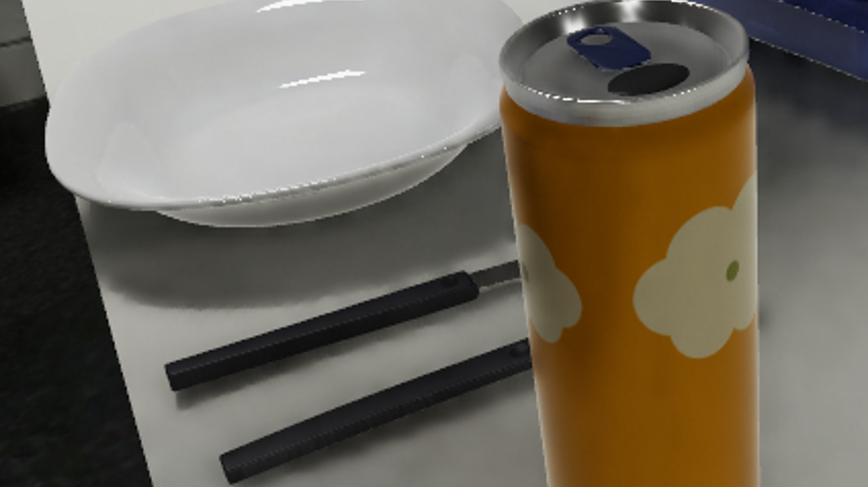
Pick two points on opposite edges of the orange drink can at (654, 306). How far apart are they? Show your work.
Actual size ≈ 5.5 cm
Opposite edges: (526, 309), (757, 304)
Apparent size = √((757 − 526)² + (309 − 304)²) = 231 px
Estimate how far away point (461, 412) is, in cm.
43.5
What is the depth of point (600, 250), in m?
0.288
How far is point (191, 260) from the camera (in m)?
0.532
